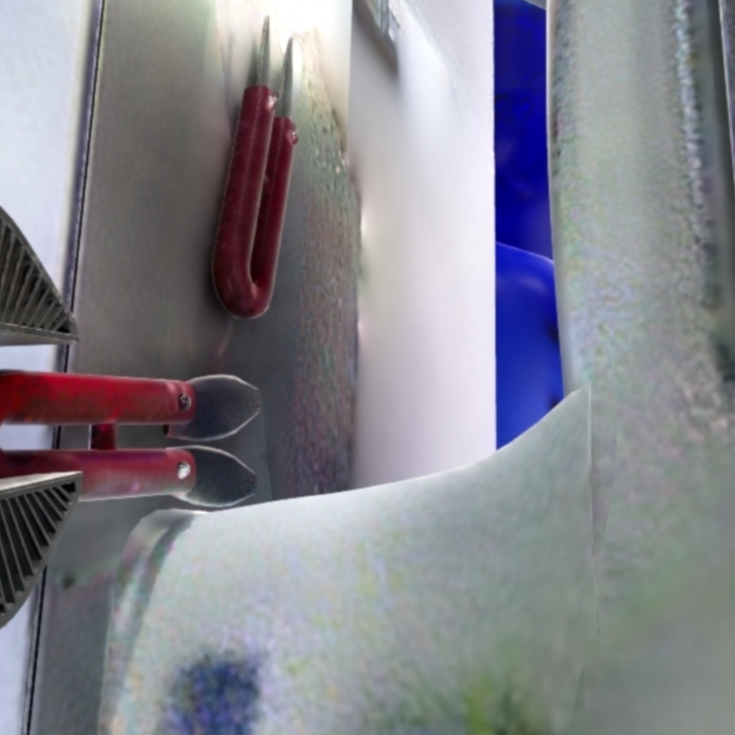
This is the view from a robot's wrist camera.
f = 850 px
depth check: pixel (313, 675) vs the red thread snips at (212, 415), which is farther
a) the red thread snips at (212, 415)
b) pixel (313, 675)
a
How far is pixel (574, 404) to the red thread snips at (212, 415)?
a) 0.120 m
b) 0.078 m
a
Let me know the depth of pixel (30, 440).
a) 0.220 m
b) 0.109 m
a
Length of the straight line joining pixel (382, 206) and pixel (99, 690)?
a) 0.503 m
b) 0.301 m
b
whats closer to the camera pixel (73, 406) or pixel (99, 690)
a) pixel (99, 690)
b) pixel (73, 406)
b
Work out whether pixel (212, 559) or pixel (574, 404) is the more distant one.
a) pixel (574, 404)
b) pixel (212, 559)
b
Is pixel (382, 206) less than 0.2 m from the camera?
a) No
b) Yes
a
